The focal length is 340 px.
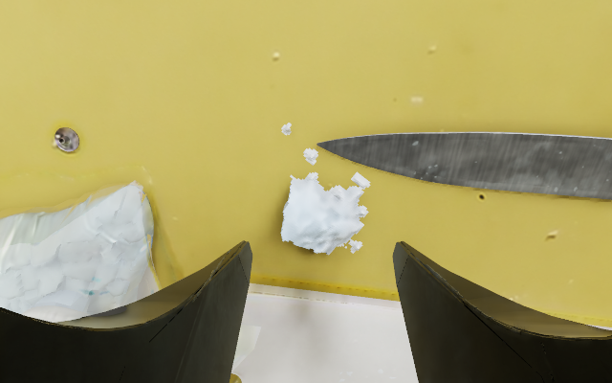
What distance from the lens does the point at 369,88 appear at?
165 mm

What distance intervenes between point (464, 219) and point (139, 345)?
0.548 feet

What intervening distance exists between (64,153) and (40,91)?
0.104 ft

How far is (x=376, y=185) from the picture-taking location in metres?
0.18

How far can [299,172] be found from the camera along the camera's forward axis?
179 mm

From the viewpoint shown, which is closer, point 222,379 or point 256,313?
point 222,379

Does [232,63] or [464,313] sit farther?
[232,63]

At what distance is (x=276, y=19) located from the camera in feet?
0.52

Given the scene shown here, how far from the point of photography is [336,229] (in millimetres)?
178

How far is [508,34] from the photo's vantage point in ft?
0.52

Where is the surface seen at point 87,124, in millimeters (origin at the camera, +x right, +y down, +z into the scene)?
(-111, -34, 175)

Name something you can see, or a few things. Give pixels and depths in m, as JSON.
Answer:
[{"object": "knife", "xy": [558, 158], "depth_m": 0.167}]

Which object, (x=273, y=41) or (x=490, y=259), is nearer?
(x=273, y=41)

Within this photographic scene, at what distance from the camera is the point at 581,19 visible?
0.506 ft

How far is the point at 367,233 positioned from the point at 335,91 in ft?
0.25

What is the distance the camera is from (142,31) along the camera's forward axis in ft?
0.53

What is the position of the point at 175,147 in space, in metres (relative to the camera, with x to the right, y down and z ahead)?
(-0.067, -0.022, 0.177)

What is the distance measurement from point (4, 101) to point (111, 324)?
174 millimetres
